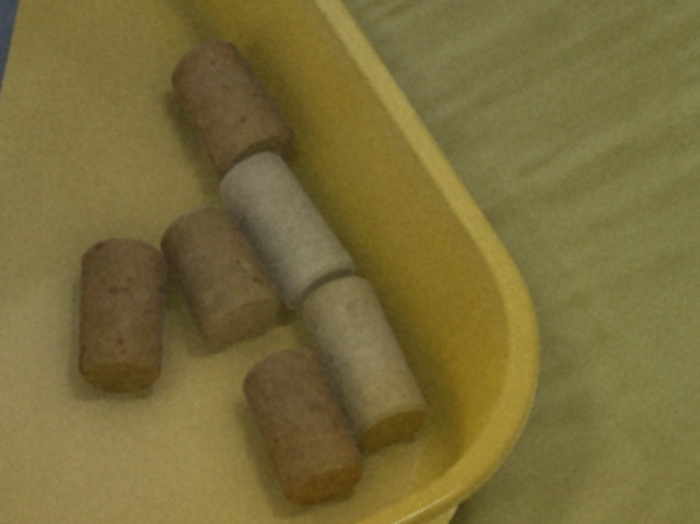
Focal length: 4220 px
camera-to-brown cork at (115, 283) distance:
1042 millimetres.
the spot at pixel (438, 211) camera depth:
1016 millimetres.
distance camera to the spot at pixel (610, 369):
1063 millimetres.
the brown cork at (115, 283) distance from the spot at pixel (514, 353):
110 millimetres.
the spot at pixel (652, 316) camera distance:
1071 millimetres.
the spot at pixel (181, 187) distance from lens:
1079 millimetres.
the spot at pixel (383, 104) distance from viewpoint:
1021 millimetres.
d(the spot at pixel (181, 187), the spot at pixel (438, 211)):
90 millimetres.
